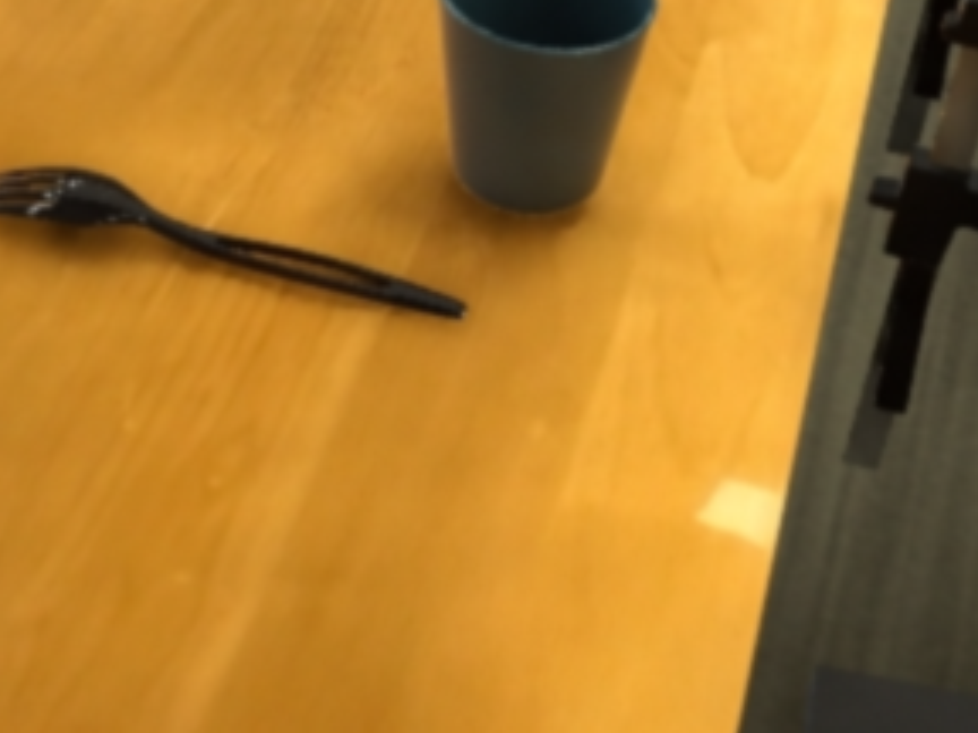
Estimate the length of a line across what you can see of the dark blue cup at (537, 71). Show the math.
True size ≈ 6.8 cm
Endpoints: (441, 71), (637, 71)
Size in pixels = 637 − 441 = 196 px
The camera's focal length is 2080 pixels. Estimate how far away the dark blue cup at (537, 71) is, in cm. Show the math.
Depth = focal length × true size ÷ size in pixels = 2080 × 6.8 ÷ 196 = 72.2 cm
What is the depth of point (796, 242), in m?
0.775
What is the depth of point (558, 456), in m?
0.677
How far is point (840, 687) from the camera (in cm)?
152.6
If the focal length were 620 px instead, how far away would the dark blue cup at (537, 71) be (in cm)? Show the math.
Depth = focal length × true size ÷ size in pixels = 620 × 6.8 ÷ 196 = 21.5 cm
